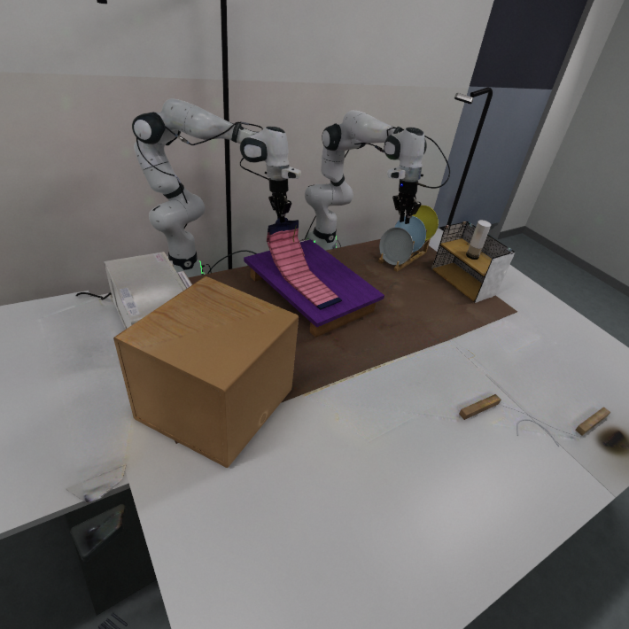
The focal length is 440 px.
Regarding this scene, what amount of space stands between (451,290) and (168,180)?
52.71 inches

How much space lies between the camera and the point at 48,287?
2.331 metres

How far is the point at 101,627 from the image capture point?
3.684ft

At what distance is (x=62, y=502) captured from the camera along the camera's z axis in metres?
1.164

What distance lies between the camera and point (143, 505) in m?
1.169

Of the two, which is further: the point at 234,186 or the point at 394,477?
the point at 234,186

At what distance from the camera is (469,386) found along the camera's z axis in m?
1.595

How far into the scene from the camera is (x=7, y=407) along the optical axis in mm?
1375

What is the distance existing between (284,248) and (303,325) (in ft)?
1.168

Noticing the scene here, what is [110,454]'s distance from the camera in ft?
4.186

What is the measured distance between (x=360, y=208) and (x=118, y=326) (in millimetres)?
1912

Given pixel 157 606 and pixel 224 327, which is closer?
pixel 224 327

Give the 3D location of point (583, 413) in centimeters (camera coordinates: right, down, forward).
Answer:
(101.1, 37.1, 153.7)

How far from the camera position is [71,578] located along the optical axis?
170.9 centimetres

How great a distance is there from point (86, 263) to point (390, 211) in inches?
78.54

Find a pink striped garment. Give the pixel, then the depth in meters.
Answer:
(311, 289), 1.798 meters

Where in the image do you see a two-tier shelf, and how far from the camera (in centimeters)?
[474, 275], 219.7 centimeters

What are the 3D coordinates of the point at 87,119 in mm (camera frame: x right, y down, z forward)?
(-938, -818, 1992)

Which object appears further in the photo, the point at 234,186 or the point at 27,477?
the point at 234,186

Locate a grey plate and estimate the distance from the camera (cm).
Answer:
[397,243], 216.5 cm
